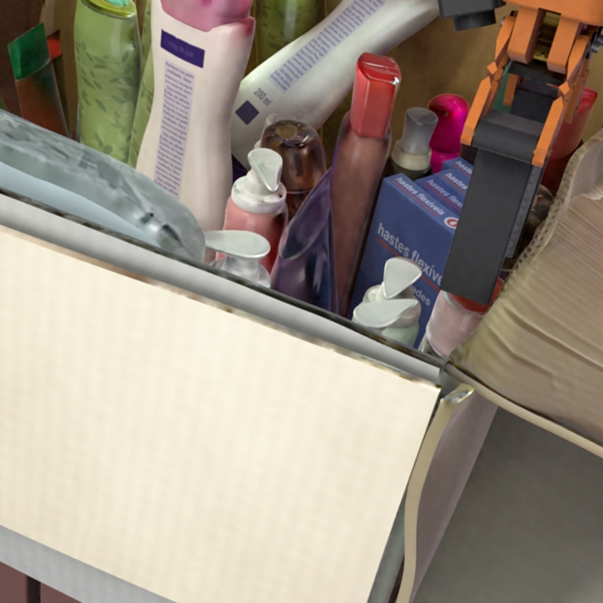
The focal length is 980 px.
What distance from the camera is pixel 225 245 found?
44.9 centimetres

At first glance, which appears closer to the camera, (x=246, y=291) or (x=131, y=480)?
(x=246, y=291)

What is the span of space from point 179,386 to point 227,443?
0.030 m

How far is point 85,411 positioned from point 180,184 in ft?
0.657

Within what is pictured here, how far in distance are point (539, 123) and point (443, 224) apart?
0.633ft

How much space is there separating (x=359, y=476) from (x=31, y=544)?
206 mm

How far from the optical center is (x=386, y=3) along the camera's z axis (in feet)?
2.016

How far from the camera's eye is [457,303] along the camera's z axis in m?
0.425

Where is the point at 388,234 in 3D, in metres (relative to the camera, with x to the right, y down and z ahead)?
(0.054, -0.041, 0.602)

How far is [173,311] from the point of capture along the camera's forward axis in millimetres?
361

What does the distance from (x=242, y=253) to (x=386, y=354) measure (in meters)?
0.123

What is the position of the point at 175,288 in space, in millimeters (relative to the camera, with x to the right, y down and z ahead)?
(-46, -5, 358)

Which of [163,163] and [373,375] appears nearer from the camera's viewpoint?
[373,375]

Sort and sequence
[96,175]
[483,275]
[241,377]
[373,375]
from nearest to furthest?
[373,375]
[241,377]
[483,275]
[96,175]

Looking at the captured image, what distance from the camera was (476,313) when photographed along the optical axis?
1.379ft

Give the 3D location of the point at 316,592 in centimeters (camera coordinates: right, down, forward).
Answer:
(0.6, 12.3, 41.5)

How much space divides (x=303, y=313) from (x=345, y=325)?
0.016 meters

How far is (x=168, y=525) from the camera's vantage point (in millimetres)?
426

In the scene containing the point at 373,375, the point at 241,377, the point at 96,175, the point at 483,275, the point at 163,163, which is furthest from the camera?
the point at 163,163

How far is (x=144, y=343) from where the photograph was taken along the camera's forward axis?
375 millimetres

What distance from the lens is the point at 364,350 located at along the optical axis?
13.72 inches

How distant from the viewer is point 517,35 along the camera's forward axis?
360mm

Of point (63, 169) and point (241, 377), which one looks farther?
point (63, 169)
